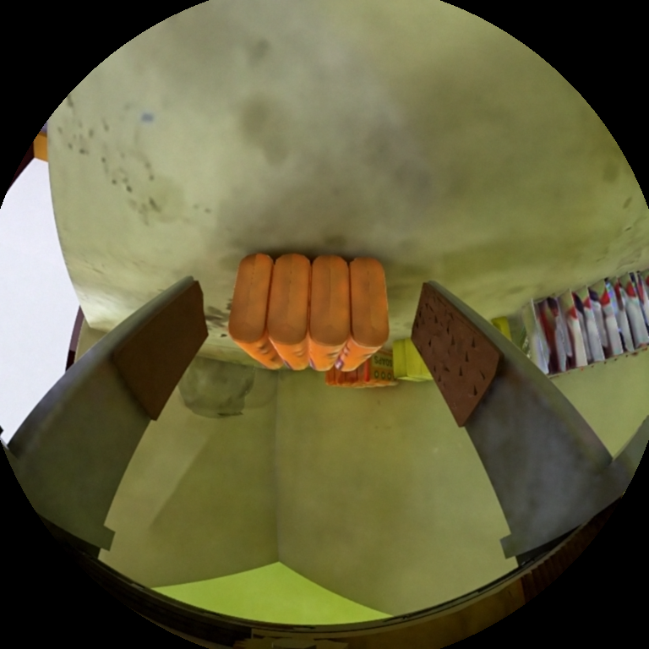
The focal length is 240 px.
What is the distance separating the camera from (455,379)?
0.195 feet

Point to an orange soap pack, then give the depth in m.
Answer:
[355,307], 0.090 m

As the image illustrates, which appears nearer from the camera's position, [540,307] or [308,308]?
[308,308]

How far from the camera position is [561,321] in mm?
112

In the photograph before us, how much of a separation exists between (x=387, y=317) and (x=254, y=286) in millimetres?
54

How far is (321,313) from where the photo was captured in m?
0.089

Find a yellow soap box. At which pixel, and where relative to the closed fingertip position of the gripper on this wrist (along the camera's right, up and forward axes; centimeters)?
(403, 373), offset (8.0, -5.2, 12.4)

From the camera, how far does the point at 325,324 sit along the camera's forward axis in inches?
3.44

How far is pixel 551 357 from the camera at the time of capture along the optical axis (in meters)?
0.114

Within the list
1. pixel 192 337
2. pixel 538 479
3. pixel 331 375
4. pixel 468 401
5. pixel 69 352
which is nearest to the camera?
pixel 538 479

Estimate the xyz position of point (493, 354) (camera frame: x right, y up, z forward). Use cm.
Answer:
(3.8, -0.7, 4.4)

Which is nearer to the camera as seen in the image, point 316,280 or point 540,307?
point 316,280

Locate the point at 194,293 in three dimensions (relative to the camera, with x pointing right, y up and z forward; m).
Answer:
(-0.047, 0.011, 0.077)

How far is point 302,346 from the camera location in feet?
0.311

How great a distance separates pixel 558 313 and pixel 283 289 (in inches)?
7.42

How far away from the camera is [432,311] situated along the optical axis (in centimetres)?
7.6

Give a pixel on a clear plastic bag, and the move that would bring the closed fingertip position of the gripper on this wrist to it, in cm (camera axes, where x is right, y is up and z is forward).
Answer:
[204, 379], offset (-16.9, -8.6, 22.3)

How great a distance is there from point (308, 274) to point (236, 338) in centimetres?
3.8

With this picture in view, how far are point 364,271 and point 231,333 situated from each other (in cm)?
5.9

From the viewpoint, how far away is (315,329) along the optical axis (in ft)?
0.284
